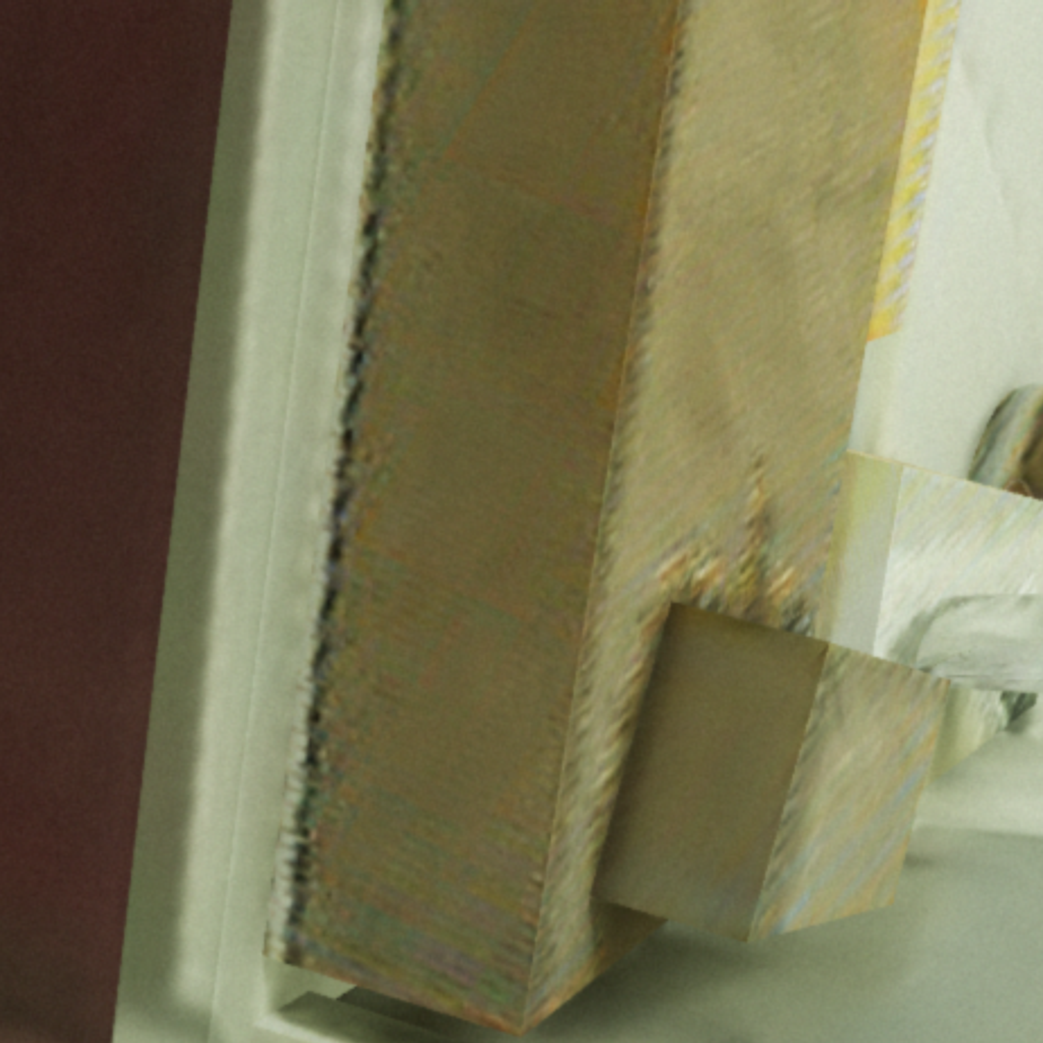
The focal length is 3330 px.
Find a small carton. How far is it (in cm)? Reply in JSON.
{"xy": [759, 829], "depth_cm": 87.7}
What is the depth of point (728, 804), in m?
0.881
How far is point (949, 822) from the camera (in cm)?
115.6
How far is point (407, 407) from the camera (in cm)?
85.0
